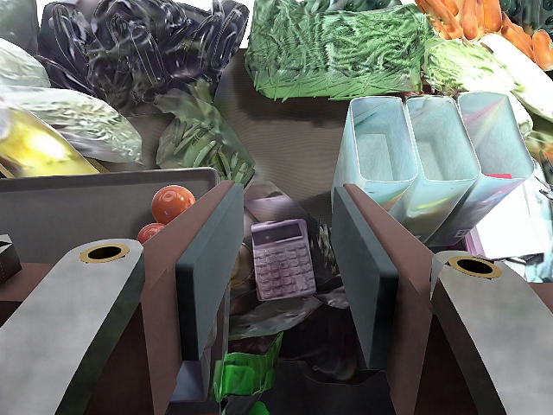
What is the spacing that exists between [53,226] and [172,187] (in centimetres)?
16.2

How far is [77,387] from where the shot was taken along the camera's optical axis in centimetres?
2.5

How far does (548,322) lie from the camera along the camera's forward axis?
3.1 centimetres

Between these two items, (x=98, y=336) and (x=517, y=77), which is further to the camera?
(x=517, y=77)

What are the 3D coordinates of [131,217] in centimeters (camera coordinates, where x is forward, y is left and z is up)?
(41.0, 18.0, -1.2)

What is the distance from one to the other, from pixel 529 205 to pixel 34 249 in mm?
809

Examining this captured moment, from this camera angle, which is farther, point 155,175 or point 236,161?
point 236,161

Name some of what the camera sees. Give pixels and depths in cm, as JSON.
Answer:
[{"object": "pink calculator", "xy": [281, 246], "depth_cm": 63.9}]

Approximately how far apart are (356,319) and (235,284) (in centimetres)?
57.7

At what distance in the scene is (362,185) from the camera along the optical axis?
17.88 inches

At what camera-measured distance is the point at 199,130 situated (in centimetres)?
73.3

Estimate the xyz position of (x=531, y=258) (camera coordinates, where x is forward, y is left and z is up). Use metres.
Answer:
(0.604, -0.468, -0.093)

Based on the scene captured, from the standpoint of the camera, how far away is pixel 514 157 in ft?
1.60

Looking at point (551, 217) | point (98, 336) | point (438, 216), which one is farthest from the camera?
point (551, 217)

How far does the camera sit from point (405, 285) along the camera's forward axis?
49 mm

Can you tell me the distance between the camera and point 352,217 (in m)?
0.08

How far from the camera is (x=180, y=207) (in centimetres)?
37.3

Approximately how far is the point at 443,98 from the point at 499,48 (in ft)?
1.27
